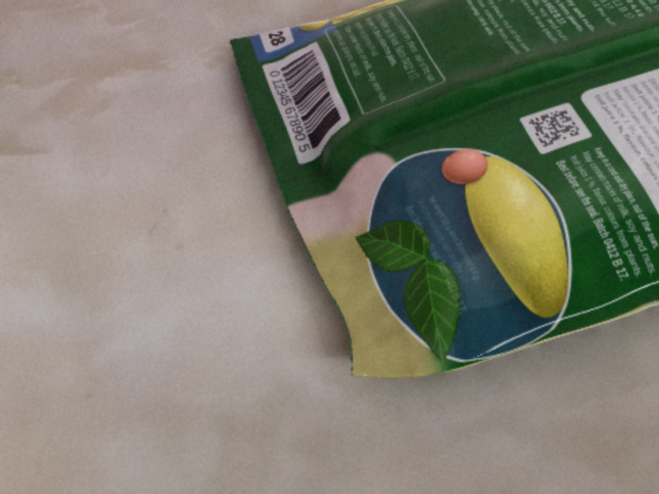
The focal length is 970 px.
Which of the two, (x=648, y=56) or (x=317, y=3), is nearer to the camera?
(x=648, y=56)

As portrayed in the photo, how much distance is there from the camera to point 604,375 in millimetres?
234

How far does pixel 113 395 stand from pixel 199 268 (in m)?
0.041

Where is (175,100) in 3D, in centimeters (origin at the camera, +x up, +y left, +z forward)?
(4.4, 4.6, 28.7)

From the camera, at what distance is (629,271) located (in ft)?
0.708

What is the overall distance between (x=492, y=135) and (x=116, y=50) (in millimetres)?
128

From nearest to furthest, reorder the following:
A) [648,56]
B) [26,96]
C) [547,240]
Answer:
[547,240]
[648,56]
[26,96]

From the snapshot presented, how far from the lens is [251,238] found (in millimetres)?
259

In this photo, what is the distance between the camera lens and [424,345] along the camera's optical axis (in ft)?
0.692

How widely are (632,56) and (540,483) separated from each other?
4.30 inches

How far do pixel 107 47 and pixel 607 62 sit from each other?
151mm

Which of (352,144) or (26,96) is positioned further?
(26,96)

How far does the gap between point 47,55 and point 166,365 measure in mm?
118

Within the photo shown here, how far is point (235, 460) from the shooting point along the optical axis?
0.733 ft

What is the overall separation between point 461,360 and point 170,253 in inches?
3.48

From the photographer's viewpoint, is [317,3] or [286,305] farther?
[317,3]

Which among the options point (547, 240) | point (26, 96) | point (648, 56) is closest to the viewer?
point (547, 240)

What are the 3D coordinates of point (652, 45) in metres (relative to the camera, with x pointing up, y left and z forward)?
(0.051, -0.082, 0.246)

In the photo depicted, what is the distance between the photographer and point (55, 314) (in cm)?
24.6

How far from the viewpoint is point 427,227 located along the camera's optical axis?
22.8 centimetres

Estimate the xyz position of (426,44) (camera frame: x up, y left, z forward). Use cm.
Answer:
(5.5, -2.6, 26.4)

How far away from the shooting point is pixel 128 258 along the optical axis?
256 mm

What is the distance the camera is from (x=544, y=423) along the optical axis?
22.7cm
